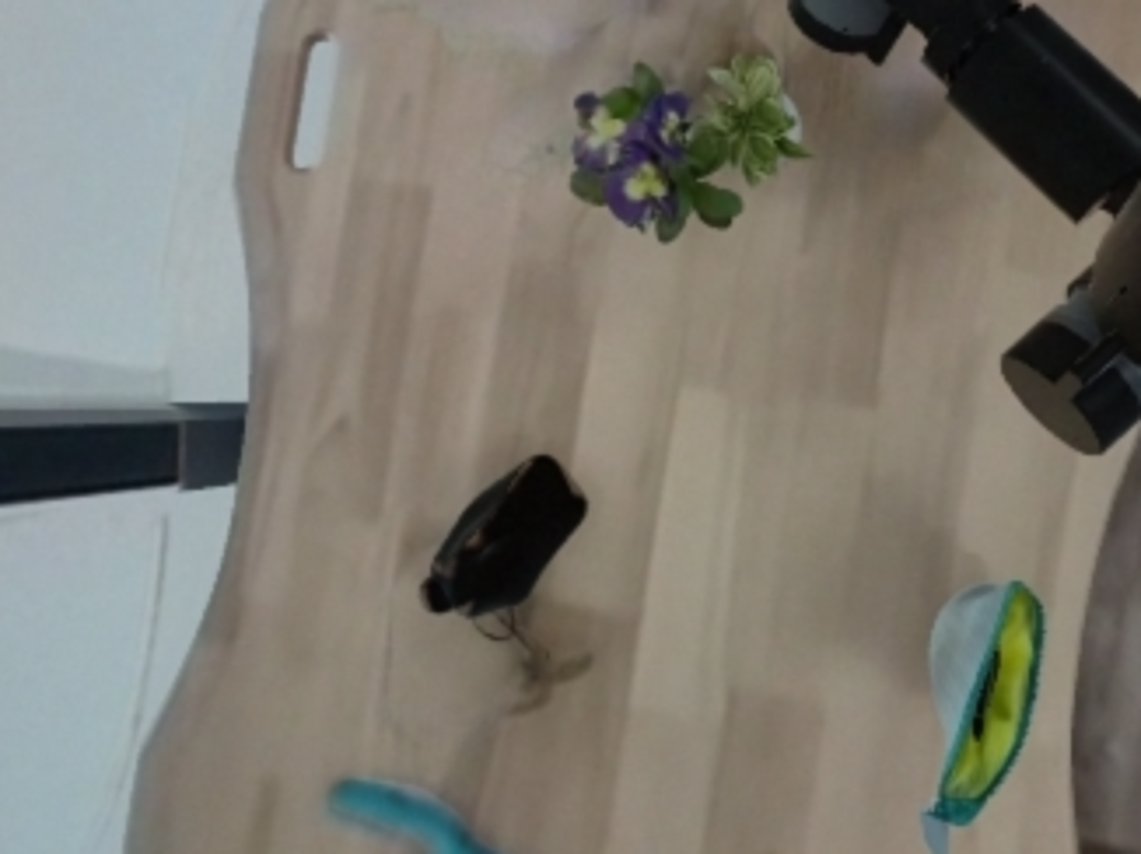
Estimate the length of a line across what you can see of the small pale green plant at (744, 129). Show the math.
True size ≈ 9.3 cm
Opposite edges: (715, 66), (766, 177)
Apparent size = √((766 - 715)² + (177 - 66)²) = 122 px
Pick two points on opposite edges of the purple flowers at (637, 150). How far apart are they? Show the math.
True size ≈ 13.7 cm
Opposite edges: (574, 103), (731, 220)
Apparent size = √((731 - 574)² + (220 - 103)²) = 196 px
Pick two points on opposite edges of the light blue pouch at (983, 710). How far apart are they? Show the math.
True size ≈ 15.2 cm
Opposite edges: (978, 814), (991, 581)
Apparent size = √((991 - 978)² + (814 - 581)²) = 233 px
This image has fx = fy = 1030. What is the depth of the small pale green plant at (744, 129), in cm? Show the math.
Distance = focal length · true size / apparent size = 1030 · 9.3 / 122 = 78.5 cm
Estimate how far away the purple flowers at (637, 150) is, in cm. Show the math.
Distance = focal length · true size / apparent size = 1030 · 13.7 / 196 = 72.0 cm
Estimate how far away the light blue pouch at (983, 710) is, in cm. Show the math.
Distance = focal length · true size / apparent size = 1030 · 15.2 / 233 = 67.2 cm
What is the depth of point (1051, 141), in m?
0.558
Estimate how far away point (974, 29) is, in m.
0.572
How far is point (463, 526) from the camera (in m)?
0.782
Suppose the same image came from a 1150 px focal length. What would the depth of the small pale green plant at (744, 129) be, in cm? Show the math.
Distance = focal length · true size / apparent size = 1150 · 9.3 / 122 = 87.7 cm
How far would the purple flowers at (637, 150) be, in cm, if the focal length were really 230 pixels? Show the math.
Distance = focal length · true size / apparent size = 230 · 13.7 / 196 = 16.1 cm
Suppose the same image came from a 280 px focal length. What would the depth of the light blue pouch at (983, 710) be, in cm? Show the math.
Distance = focal length · true size / apparent size = 280 · 15.2 / 233 = 18.3 cm
